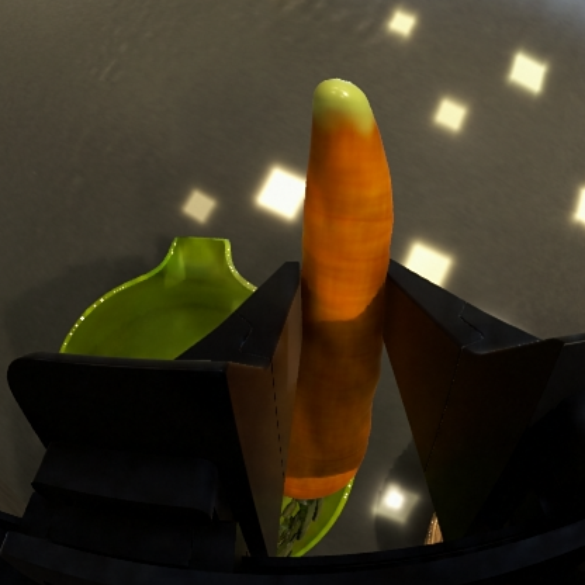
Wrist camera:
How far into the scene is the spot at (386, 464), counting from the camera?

28.8cm

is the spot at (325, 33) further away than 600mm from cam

no

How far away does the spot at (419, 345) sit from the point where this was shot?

8.0cm

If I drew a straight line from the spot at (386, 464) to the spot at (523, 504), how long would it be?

26.6cm

